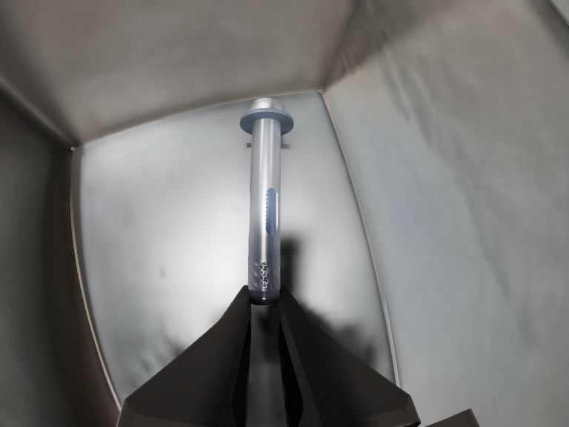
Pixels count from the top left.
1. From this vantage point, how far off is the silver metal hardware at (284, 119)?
10.5 cm
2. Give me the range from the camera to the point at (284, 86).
13.9 cm
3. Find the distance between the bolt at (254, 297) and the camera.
9.3 cm
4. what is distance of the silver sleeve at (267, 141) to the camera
10.2 cm
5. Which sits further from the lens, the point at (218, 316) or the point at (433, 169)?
the point at (218, 316)
